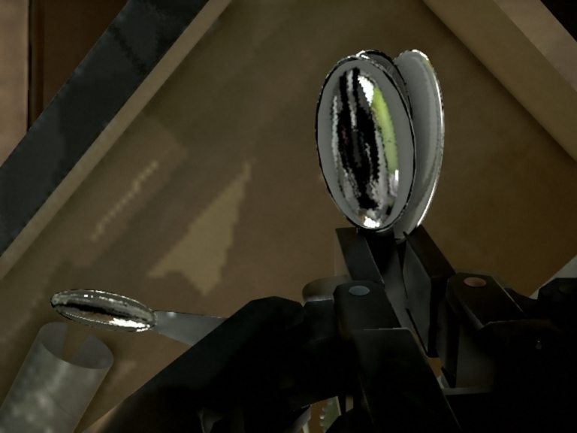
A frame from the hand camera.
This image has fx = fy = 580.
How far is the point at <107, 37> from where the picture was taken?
19.0 centimetres
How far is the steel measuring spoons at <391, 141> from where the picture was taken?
15.3 centimetres
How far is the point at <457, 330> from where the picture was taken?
12.6 centimetres
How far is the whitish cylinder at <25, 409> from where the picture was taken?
34.9 centimetres
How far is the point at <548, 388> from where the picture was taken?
8.7 centimetres
